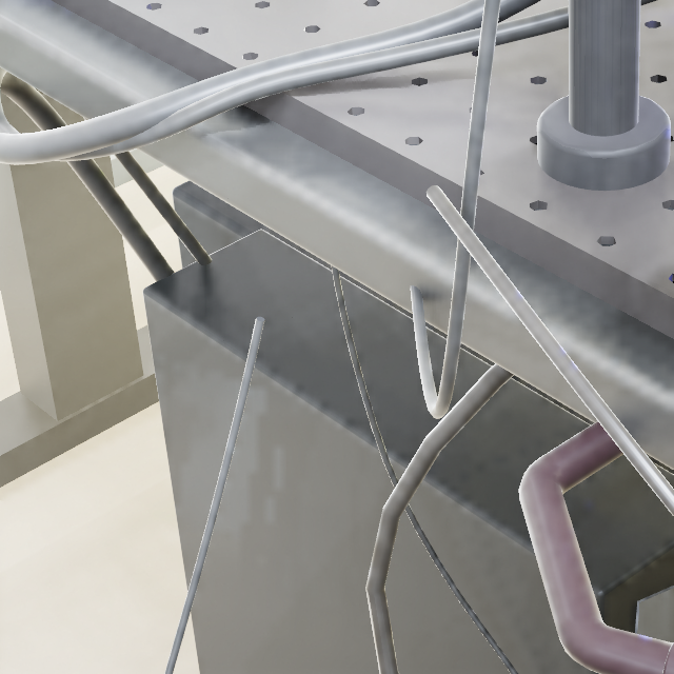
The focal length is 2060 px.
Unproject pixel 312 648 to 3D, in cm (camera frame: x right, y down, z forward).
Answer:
(-1.4, 17.9, 118.8)

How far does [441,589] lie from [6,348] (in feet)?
3.193

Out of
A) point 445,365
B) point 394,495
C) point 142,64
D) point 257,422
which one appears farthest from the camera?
point 257,422

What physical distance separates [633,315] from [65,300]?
43.27 inches

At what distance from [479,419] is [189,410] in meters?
0.208

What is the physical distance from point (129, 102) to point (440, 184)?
0.150 metres

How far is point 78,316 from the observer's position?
1705 mm

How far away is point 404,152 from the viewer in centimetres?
69.7

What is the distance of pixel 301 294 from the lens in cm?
114.5

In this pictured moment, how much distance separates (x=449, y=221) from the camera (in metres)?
0.506

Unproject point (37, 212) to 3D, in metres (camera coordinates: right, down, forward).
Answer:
(-0.237, -0.099, 1.631)

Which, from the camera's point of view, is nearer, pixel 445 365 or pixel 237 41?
pixel 445 365

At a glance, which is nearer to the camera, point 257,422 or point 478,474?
point 478,474

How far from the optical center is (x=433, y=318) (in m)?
0.679

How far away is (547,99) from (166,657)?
947 millimetres

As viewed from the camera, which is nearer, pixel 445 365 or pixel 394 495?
pixel 445 365

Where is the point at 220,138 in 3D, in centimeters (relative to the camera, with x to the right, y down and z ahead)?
(-4.2, -7.1, 74.2)

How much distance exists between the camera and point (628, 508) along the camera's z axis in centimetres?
97.9

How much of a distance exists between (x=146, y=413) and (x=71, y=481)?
0.108 meters

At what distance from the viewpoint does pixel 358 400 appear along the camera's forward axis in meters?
1.062

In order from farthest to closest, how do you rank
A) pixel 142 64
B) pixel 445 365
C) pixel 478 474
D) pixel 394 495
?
1. pixel 478 474
2. pixel 142 64
3. pixel 394 495
4. pixel 445 365

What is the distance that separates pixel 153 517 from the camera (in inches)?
67.82

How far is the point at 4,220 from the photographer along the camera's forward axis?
164.5 centimetres
